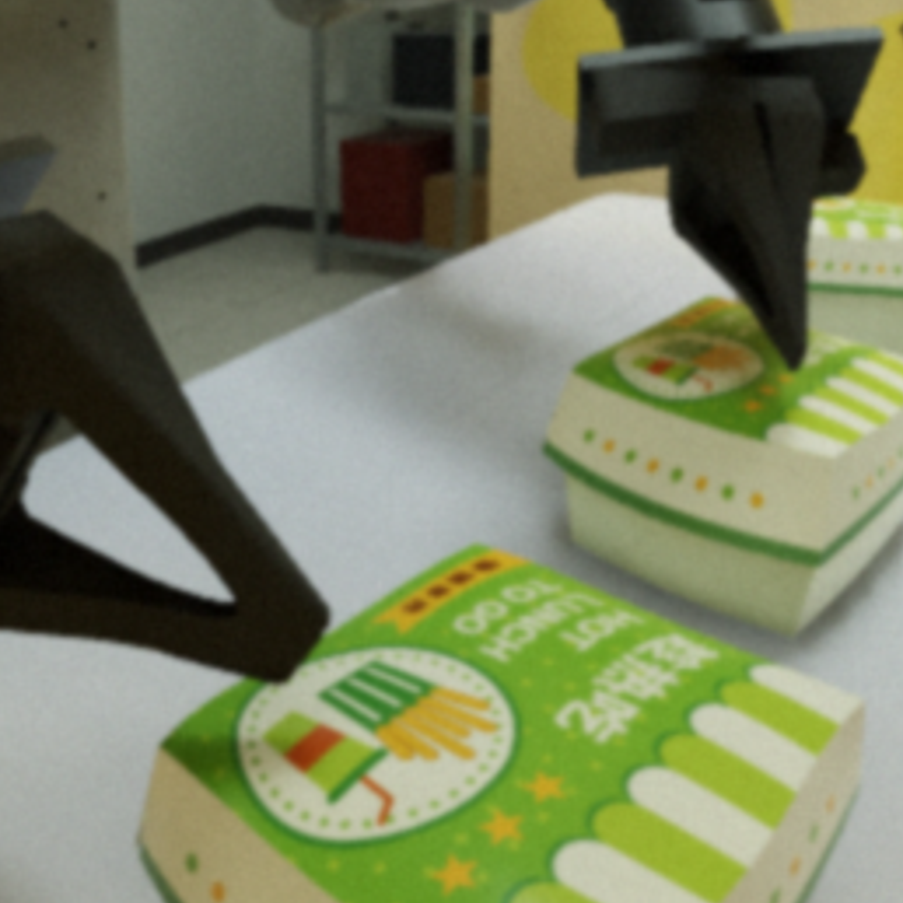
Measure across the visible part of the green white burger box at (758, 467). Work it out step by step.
Real size ≈ 13.2 cm
Opposite edges: (560, 401), (902, 515)
Size in the image = √((902 - 560)² + (515 - 401)²) = 360 px
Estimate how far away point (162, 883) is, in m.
0.20
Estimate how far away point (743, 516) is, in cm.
33.9
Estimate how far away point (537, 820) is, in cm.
17.8
